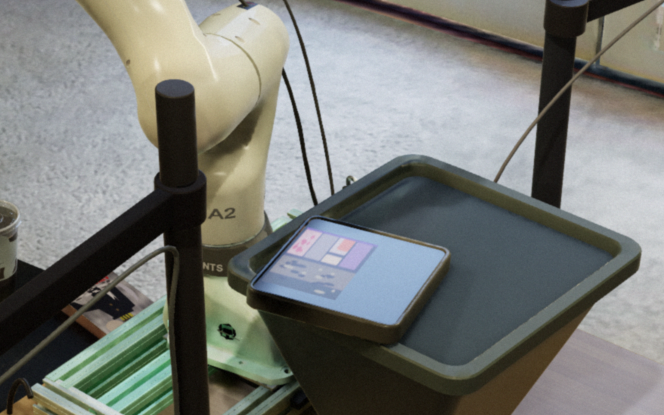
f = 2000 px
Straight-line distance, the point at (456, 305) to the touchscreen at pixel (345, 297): 0.13m.
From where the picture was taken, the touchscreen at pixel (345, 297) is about 2.09m away.
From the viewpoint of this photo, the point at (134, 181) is 4.08m away.
